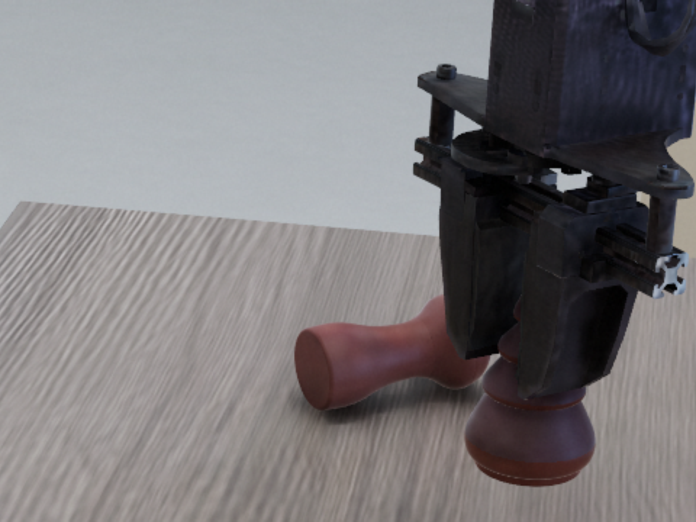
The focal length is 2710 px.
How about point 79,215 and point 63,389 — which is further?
point 79,215

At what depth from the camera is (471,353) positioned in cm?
70.1

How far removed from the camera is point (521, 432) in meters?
0.690

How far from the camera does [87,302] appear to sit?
0.865m

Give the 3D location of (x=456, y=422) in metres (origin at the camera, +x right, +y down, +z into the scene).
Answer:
(0.031, 0.047, 0.789)

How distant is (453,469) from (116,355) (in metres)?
0.123

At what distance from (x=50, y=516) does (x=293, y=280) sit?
196 mm

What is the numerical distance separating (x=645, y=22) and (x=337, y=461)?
171mm

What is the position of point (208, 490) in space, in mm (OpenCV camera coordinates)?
(-38, 62, 737)

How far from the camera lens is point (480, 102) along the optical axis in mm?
690

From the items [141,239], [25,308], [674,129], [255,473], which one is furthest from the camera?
[141,239]

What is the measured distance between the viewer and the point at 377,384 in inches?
31.12

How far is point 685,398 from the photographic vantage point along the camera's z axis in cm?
81.5

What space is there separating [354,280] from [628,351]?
0.100 meters

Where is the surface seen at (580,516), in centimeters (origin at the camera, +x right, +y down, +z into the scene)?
(6.3, 6.9, 73.3)

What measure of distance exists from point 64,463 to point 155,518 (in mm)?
42

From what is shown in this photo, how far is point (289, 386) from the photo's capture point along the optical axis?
80.8 cm

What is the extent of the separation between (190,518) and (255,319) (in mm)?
147

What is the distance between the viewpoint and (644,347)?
2.796 ft

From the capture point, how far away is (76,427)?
77.3 centimetres

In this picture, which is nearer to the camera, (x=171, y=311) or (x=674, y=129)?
(x=674, y=129)

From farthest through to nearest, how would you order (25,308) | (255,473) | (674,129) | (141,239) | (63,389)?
1. (141,239)
2. (25,308)
3. (63,389)
4. (255,473)
5. (674,129)

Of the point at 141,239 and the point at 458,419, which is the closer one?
the point at 458,419
